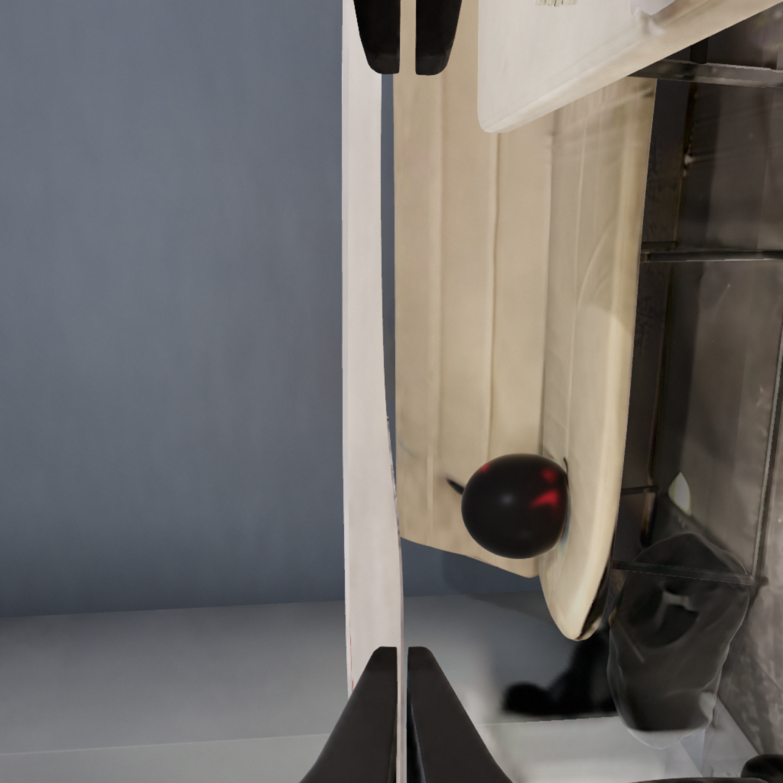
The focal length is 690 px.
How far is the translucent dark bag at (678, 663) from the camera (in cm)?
179.8
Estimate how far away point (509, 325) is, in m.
1.934
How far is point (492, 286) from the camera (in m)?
1.957
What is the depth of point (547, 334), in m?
1.853
